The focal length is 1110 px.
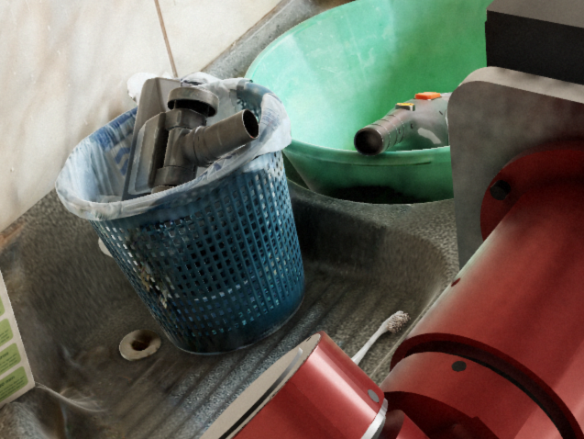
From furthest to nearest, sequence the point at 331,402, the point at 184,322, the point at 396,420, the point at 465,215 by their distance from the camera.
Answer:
the point at 184,322, the point at 465,215, the point at 396,420, the point at 331,402

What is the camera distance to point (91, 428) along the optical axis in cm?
120.8

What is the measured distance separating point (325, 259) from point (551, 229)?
2.615 ft

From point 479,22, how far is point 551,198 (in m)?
1.074

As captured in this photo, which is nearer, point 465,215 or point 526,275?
point 526,275

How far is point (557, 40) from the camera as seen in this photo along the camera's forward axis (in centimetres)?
60.6

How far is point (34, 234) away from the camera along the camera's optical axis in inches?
52.38

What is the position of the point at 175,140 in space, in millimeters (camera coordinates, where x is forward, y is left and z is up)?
(1203, 127, 86)

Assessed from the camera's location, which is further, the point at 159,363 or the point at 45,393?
the point at 159,363

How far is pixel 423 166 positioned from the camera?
1.310m

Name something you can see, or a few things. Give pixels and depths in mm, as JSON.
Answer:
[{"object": "white drain ring", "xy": [145, 347], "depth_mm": 1335}, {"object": "blue plastic bin", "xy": [213, 295], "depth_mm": 1252}]

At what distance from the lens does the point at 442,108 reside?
1.410m

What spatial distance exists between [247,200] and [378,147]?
0.605 ft

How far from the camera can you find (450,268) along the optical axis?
122.1 cm

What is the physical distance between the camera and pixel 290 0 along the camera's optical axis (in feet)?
5.401

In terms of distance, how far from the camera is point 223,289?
1.218m

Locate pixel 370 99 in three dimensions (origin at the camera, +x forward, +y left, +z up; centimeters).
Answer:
(166.2, -11.7, 17.8)

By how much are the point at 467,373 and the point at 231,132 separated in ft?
2.235
